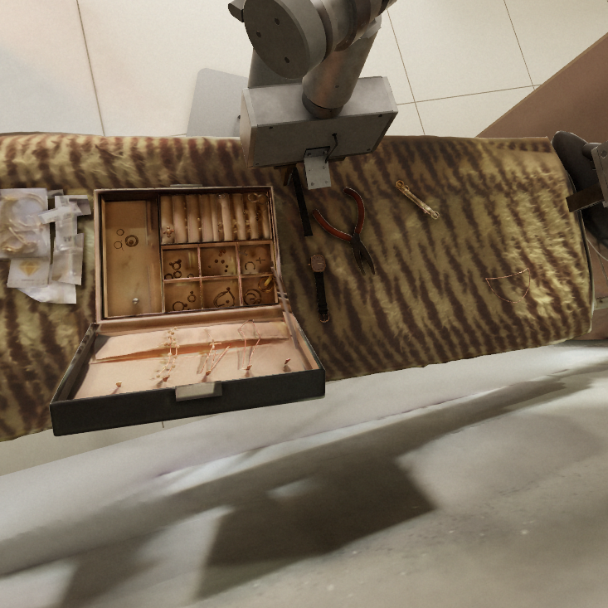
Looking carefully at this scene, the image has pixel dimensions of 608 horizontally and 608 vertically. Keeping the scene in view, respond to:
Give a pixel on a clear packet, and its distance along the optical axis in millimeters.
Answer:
(61,270), 527 millimeters

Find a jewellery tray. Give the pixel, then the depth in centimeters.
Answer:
[127, 280], 51.8 centimeters

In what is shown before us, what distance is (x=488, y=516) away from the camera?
0.391 metres

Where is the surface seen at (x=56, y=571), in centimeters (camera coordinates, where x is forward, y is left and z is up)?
(51.5, 25.6, -27.5)

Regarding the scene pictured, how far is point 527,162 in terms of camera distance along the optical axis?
661 millimetres

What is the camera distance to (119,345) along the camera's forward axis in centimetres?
45.1

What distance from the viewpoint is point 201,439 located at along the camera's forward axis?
41.49 inches

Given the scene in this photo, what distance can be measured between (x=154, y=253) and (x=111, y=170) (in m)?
0.126

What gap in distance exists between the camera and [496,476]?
463 millimetres

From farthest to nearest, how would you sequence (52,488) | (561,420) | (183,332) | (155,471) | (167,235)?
(52,488) > (155,471) > (561,420) > (167,235) > (183,332)

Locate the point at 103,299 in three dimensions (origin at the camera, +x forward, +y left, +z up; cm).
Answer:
(49.2, 21.2, 0.6)

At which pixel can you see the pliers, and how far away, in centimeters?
(357,248), 60.4 centimeters

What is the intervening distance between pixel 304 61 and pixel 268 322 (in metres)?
0.298

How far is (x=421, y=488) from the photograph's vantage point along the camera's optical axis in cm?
48.3

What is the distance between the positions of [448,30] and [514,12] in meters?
0.336

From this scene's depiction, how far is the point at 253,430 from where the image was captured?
3.313ft

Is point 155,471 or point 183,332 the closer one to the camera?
point 183,332

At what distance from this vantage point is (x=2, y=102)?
1314mm

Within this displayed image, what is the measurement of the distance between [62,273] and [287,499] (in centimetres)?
36.4

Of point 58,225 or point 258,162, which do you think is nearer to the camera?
point 258,162

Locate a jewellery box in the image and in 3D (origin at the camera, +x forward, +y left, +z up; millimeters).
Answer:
(231,377), at (405, 63, -62)
